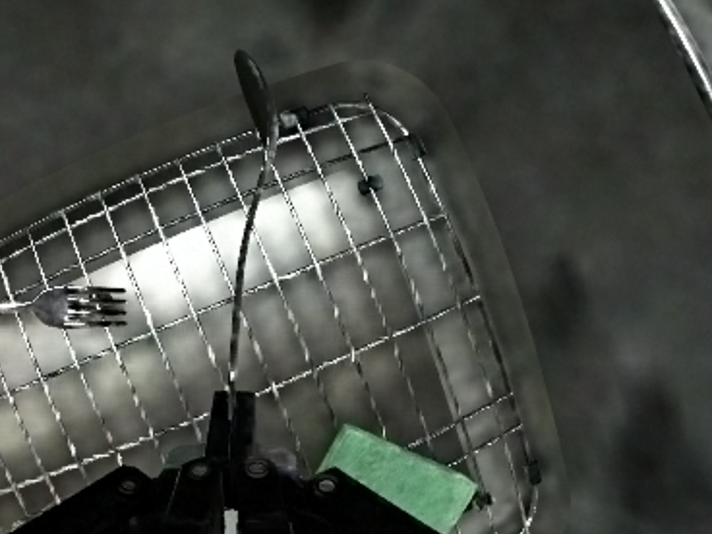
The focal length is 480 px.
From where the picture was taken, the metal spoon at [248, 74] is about 19 cm away.
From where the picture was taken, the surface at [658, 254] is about 20 cm away.
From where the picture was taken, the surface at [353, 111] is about 33 cm away.
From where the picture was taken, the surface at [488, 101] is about 27 cm away.
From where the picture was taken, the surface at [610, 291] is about 23 cm away.
